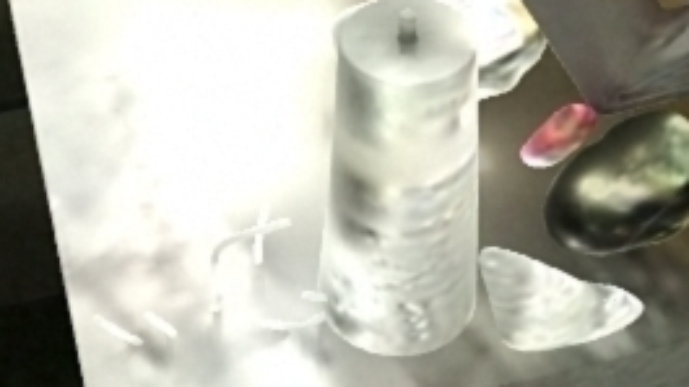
Q: Am I right that the spot at pixel <417, 61> is closer to the camera than the spot at pixel <323, 281>, or not? Write 1 for yes and 0 for no.
A: 1
Q: How far are the spot at pixel <591, 3> and the spot at pixel <406, 237> from each other?
A: 14.2 cm
Q: Compute the depth of the tapered cylinder at <414, 190> in camera coordinates.
A: 59.7 cm
Q: What distance is the small white wedge at <547, 297> from the camera at?
A: 63.3 cm
Q: how far is the tapered cylinder at <414, 190> from the small white wedge at <547, 297> in real life
A: 9.2 cm
Q: Q: distance between the spot at pixel <347, 162> and the spot at pixel <417, 61>?
A: 6.9 cm
Q: How far does the spot at pixel <406, 237> lie from the point of view of this shot?
A: 62.0 cm
Q: Where along the depth axis is the spot at pixel <591, 3>, counting from the camera?
A: 60.1 cm
